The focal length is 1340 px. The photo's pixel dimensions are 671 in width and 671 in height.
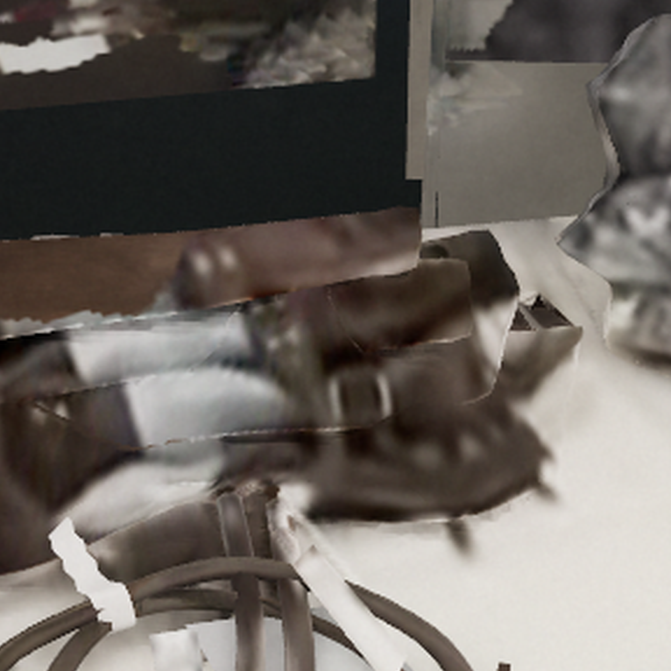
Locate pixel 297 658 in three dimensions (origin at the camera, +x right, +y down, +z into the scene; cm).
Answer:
(-2.0, 17.1, 70.2)

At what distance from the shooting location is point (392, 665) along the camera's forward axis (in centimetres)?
70.0

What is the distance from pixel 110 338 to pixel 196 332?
0.059m

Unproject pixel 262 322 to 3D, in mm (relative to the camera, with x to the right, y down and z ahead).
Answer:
(-50, -9, 921)

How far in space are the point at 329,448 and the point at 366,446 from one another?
0.025 metres

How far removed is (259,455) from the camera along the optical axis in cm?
88.0

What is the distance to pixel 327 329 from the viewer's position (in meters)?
0.921

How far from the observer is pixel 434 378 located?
936 mm

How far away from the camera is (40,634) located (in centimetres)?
71.1

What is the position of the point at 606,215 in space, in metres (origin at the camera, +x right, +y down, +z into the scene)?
(0.206, -0.091, 1.038)

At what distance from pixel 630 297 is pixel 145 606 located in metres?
0.487

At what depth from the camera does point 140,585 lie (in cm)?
75.3

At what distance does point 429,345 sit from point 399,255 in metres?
0.073

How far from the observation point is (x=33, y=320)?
0.887 m

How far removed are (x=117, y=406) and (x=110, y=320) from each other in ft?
0.204

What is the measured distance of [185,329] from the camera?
91.9 cm

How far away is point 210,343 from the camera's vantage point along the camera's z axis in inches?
35.96
